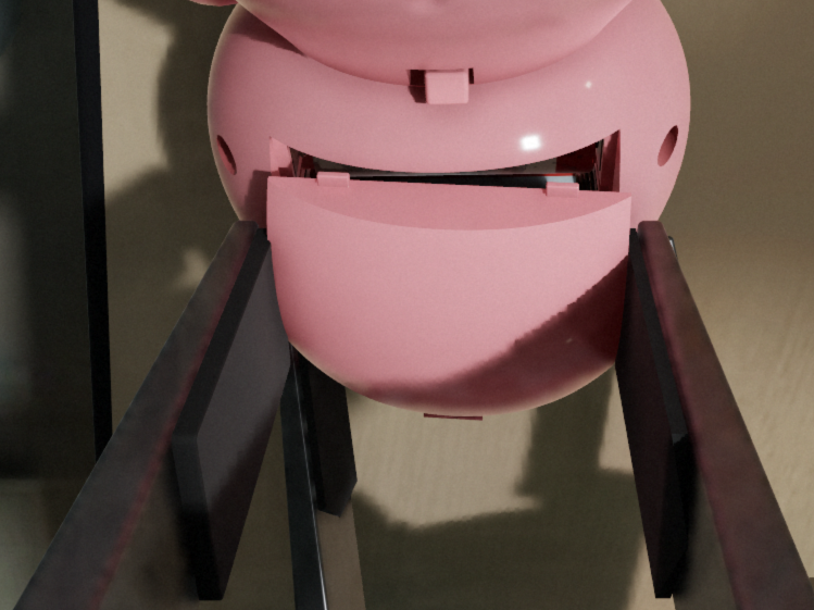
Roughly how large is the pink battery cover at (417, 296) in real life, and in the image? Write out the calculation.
Real span ≈ 5.7 cm
Opposite edges: (276, 290), (623, 306)
Span in pixels = √((623 − 276)² + (306 − 290)²) = 347 px
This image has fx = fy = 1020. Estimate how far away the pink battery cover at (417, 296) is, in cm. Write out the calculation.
Distance from the camera = focal length × real span ÷ span in pixels = 1020 × 5.7 ÷ 347 = 16.8 cm
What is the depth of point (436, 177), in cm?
18.7
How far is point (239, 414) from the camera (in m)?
0.144
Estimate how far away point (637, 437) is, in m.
0.153
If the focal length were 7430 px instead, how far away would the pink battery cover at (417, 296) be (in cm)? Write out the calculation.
Distance from the camera = focal length × real span ÷ span in pixels = 7430 × 5.7 ÷ 347 = 122.0 cm
